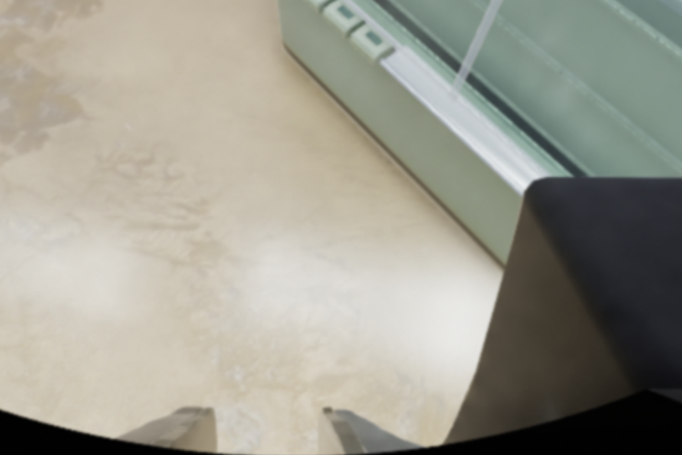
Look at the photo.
Q: State the distance between the gripper fingertips and the point at x=135, y=372. Report lengths in centimeters. Just the number.
A: 26.6
Q: to point at the point at x=243, y=402 how must the gripper move in left right and up down
Report lengths in centimeters.
A: left by 1.9, then down by 18.7
Q: how far in front of the tool tip is the point at x=243, y=402, along the approach
Report lengths in centimeters. Just the number.
A: 16.8
